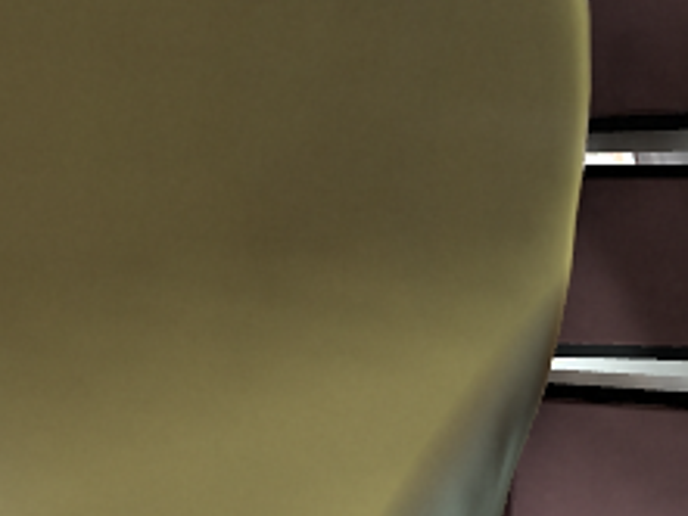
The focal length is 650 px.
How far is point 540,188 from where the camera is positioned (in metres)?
0.088

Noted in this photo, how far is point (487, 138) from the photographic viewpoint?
0.078m

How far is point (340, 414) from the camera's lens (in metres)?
0.070

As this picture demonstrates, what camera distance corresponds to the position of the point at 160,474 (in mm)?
50

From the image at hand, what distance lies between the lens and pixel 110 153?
4.2cm

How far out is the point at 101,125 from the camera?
1.62 inches

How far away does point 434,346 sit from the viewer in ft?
0.266

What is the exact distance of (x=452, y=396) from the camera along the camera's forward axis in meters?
0.087

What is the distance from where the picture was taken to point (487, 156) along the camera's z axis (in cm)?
7.8
